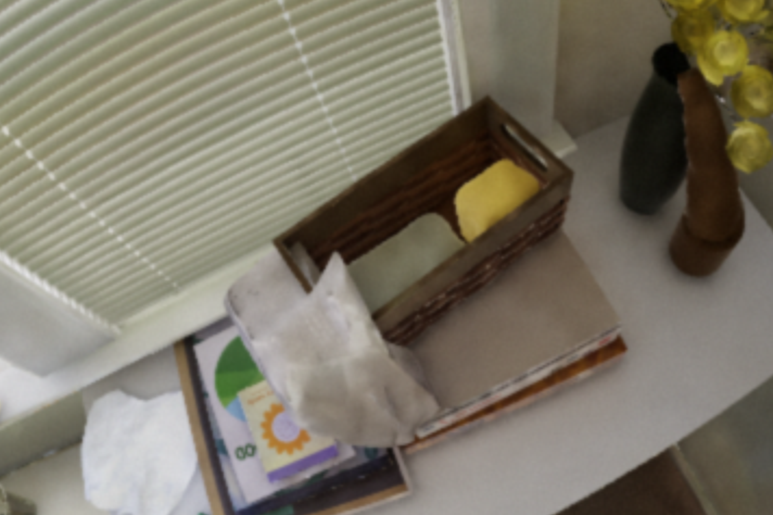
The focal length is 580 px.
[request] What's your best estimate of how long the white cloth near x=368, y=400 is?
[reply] Approximately 24.8 cm.
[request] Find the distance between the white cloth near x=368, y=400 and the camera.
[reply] Approximately 52.8 cm.
